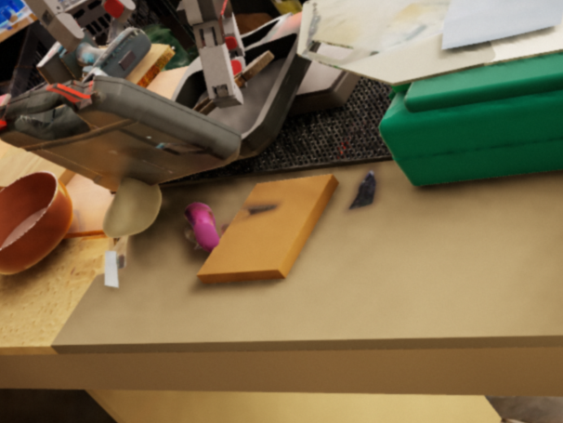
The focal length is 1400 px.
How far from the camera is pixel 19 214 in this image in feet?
7.487

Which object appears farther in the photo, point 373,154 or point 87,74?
point 87,74

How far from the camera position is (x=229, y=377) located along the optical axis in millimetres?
1808

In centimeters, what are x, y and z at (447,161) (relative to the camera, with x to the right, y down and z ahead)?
(19.7, -6.0, 166.8)

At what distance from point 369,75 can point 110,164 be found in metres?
0.417

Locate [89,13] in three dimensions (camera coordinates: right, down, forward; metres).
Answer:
(-0.493, -0.508, 3.598)

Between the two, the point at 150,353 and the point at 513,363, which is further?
the point at 150,353

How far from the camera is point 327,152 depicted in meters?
1.912

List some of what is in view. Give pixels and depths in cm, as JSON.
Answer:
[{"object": "reddish-brown bowl", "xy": [27, 223], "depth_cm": 226.8}, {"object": "flat orange-tan block", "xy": [281, 211], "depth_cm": 184.1}, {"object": "green plastic box", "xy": [419, 128], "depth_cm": 165.5}]

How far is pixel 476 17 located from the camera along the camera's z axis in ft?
5.508

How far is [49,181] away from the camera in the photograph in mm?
2239

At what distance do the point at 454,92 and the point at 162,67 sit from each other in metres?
0.919

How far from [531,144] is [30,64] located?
2.136 metres

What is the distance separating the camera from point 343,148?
189.2cm

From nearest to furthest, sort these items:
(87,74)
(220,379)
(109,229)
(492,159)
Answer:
(492,159)
(220,379)
(109,229)
(87,74)

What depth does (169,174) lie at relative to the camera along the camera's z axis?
1957mm

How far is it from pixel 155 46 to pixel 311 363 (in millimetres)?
955

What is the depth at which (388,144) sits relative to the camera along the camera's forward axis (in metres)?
1.700
